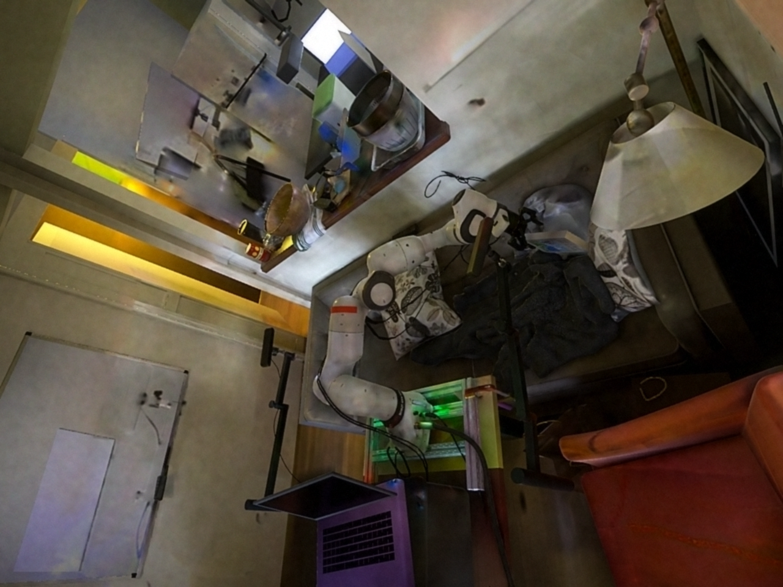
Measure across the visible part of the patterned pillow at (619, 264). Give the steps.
Physical size: about 13.4 cm
Edges: (599, 273), (638, 257)
Apparent size = sqrt((638 - 599)^2 + (273 - 257)^2) = 42 px
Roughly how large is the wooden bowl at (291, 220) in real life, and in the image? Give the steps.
Physical size: about 24.7 cm
Edges: (276, 236), (299, 189)
Apparent size = sqrt((299 - 276)^2 + (236 - 189)^2) = 52 px
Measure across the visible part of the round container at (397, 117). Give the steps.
Physical size: about 21.4 cm
Edges: (376, 146), (412, 99)
Apparent size = sqrt((412 - 376)^2 + (146 - 99)^2) = 59 px
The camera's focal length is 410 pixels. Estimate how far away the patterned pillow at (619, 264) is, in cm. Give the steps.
Distance from the camera = focal length * physical size / apparent size = 410 * 13.4 / 42 = 130.8 cm
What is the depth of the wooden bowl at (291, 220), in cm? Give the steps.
Distance from the camera = focal length * physical size / apparent size = 410 * 24.7 / 52 = 194.8 cm
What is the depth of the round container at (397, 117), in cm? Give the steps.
Distance from the camera = focal length * physical size / apparent size = 410 * 21.4 / 59 = 148.7 cm
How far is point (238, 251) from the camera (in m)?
2.29
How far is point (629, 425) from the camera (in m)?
1.10
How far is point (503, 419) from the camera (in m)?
1.85
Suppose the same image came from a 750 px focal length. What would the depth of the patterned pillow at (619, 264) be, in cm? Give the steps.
Distance from the camera = focal length * physical size / apparent size = 750 * 13.4 / 42 = 239.3 cm
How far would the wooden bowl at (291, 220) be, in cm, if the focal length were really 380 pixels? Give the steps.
Distance from the camera = focal length * physical size / apparent size = 380 * 24.7 / 52 = 180.5 cm
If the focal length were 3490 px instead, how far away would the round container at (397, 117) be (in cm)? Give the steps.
Distance from the camera = focal length * physical size / apparent size = 3490 * 21.4 / 59 = 1265.9 cm
